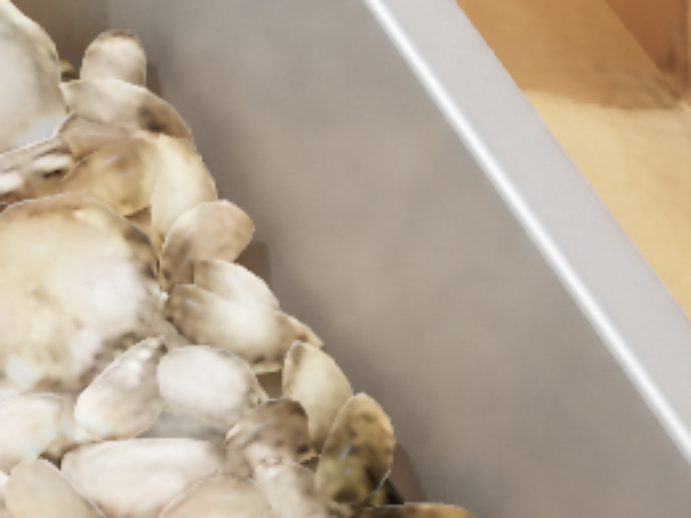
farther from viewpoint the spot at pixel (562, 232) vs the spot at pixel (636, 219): the spot at pixel (636, 219)
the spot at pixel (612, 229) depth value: 40 cm
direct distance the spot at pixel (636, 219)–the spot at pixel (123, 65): 18 cm
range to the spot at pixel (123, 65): 48 cm
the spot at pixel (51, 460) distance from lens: 44 cm
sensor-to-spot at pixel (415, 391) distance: 43 cm
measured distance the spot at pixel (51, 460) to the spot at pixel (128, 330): 3 cm
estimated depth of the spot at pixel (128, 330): 45 cm
